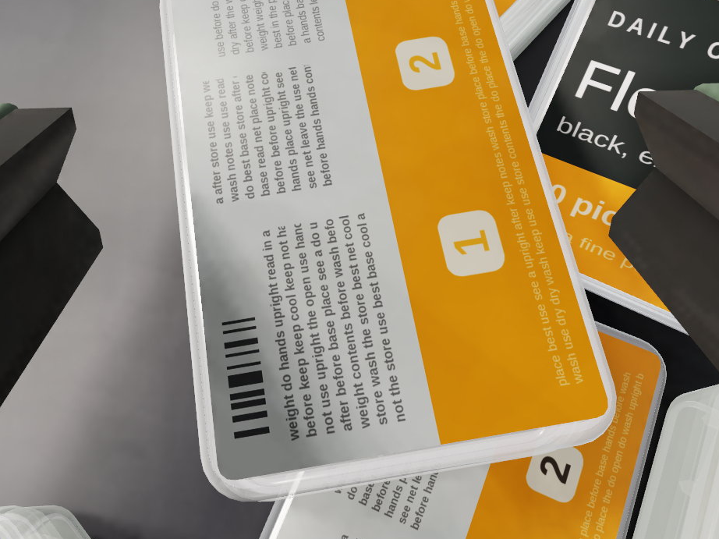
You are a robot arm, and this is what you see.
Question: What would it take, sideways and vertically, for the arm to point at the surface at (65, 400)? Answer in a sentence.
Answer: Getting the TCP in line with the surface at (65, 400) takes 0.061 m left and 0.064 m down.

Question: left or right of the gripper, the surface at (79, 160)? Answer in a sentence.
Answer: Compared with the jaws, the surface at (79, 160) is off to the left.

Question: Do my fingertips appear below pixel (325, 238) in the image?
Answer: No.

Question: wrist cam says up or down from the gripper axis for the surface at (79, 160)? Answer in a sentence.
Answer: In the wrist camera image, pointing straight at the surface at (79, 160) requires the gripper to move down.

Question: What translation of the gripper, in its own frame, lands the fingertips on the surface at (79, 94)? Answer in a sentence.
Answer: Using the gripper's own axes, the move from the fingertips to the surface at (79, 94) is 0.069 m left, 0.012 m down and 0.070 m forward.

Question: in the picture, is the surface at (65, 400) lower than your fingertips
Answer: Yes.

